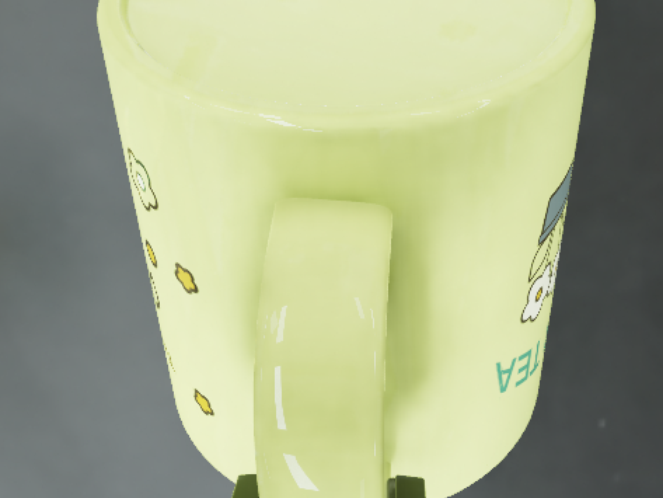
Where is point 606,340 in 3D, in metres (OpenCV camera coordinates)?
(0.089, 0.029, 0.296)

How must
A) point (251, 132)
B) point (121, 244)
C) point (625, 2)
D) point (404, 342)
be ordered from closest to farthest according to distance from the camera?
point (251, 132), point (404, 342), point (625, 2), point (121, 244)

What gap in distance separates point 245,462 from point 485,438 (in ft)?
0.16

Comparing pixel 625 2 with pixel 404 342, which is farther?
pixel 625 2

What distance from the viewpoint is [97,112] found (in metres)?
0.29

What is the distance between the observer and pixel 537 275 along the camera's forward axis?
166mm

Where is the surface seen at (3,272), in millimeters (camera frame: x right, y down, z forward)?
(-105, 8, 305)

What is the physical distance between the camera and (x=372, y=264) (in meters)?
0.13

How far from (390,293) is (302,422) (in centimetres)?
3.3

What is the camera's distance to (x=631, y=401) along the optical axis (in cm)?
30.0

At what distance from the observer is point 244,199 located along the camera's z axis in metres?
0.14

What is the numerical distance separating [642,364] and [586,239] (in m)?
0.05

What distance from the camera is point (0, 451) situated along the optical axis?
318 millimetres

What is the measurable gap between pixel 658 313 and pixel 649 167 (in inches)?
1.86

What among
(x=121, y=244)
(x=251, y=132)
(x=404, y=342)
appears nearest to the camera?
(x=251, y=132)

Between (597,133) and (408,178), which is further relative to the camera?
(597,133)

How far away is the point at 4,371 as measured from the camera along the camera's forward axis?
1.023 ft

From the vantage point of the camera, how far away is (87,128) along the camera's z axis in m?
0.29

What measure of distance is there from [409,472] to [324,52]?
83mm

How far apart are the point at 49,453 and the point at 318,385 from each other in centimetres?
22.3

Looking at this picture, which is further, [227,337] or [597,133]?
[597,133]

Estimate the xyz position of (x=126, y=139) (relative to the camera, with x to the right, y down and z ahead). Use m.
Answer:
(-0.034, -0.018, 0.155)

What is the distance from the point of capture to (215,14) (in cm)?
15.3
